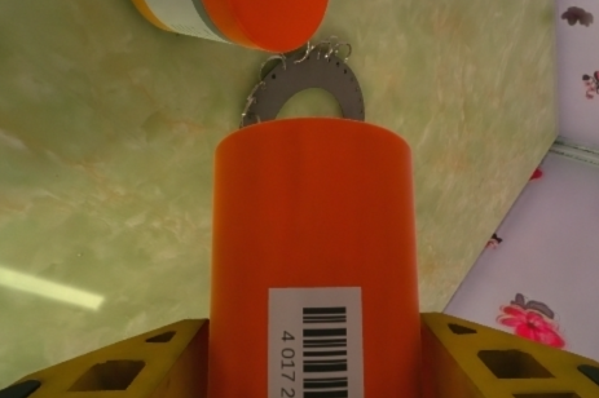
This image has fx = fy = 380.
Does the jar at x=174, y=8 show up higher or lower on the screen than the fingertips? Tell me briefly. The jar at x=174, y=8 is higher in the 2D image.
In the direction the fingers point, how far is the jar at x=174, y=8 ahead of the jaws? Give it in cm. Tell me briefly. Around 12.9 cm to go.
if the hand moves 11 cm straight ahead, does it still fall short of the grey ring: Yes.
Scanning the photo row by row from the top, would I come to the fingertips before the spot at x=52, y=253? No.
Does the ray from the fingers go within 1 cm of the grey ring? No.
